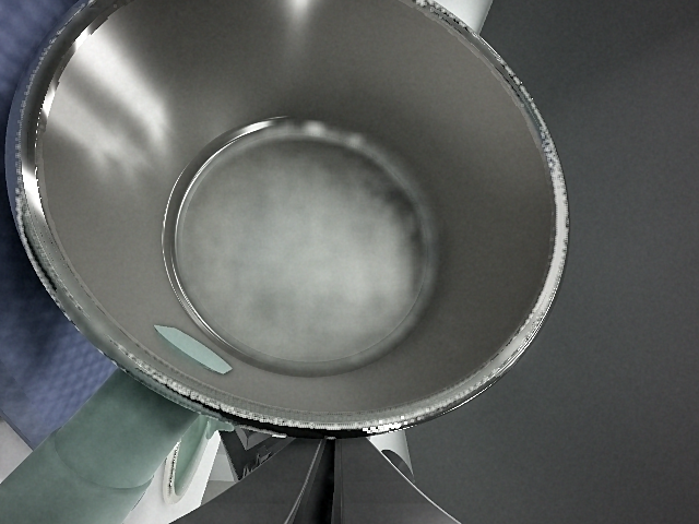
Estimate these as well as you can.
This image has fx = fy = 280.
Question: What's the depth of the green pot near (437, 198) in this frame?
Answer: 17.9cm

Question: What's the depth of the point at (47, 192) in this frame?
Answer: 6.6cm

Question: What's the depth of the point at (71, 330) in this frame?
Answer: 10.0cm

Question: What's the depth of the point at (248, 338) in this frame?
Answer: 14.2cm

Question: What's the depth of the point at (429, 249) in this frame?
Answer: 18.3cm

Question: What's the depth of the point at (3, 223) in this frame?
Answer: 7.2cm

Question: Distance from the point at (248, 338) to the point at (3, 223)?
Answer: 9.4cm

